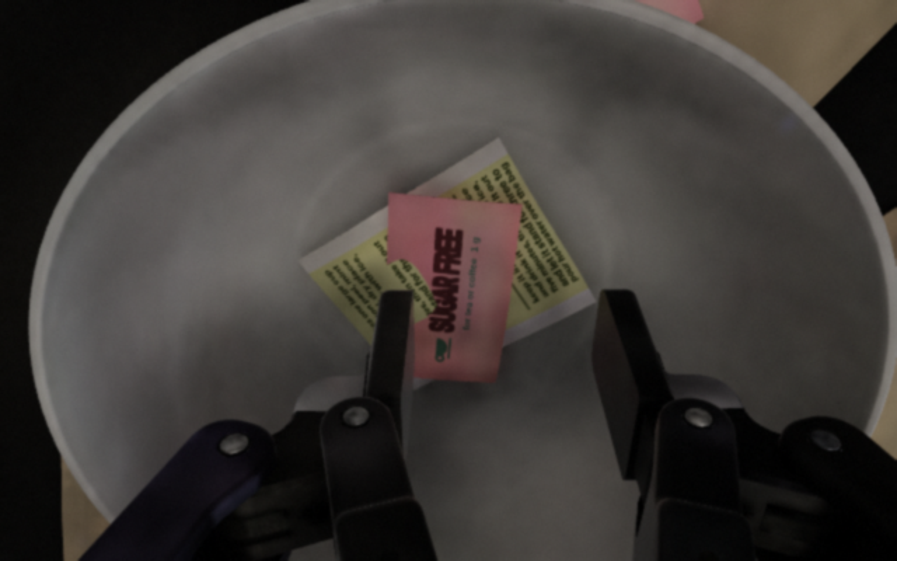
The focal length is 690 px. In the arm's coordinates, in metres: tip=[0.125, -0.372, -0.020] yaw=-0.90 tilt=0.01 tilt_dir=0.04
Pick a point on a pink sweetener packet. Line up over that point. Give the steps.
Pink sweetener packet: pixel (471, 289)
Going straight down, the gripper lands at: (494, 260)
Offset right in the image ≈ -0.005 m
Offset up in the image ≈ -0.010 m
Image right, in the arm's axes = (cos(yaw), sin(yaw)) = (cos(-0.90), sin(-0.90)) = (0.622, -0.783)
Image up, in the arm's axes = (-sin(yaw), cos(yaw)) = (0.783, 0.622)
Move = offset right · image right + offset up · image up = -0.005 · (0.622, -0.783) + (-0.010) · (0.783, 0.622) = (-0.011, -0.002) m
Goal = tip + move = (0.125, -0.372) + (-0.011, -0.002) = (0.114, -0.374) m
Distance to move = √((-0.011)² + (-0.002)²) = 0.011 m
Lined up to begin with (within 0.02 m)? 0.011 < 0.02, so yes
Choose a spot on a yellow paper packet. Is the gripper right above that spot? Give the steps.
Yellow paper packet: pixel (550, 268)
Going straight down, the gripper lands at: (494, 260)
Offset right in the image ≈ 0.016 m
Offset up in the image ≈ -0.004 m
Image right, in the arm's axes = (cos(yaw), sin(yaw)) = (cos(-0.90), sin(-0.90)) = (0.622, -0.783)
Image up, in the arm's axes = (-sin(yaw), cos(yaw)) = (0.783, 0.622)
Move = offset right · image right + offset up · image up = 0.016 · (0.622, -0.783) + (-0.004) · (0.783, 0.622) = (0.007, -0.015) m
Goal = tip + move = (0.125, -0.372) + (0.007, -0.015) = (0.132, -0.387) m
Distance to move = √(0.007² + (-0.015)²) = 0.017 m
Lined up (within 0.02 m)? 0.017 < 0.02, so yes
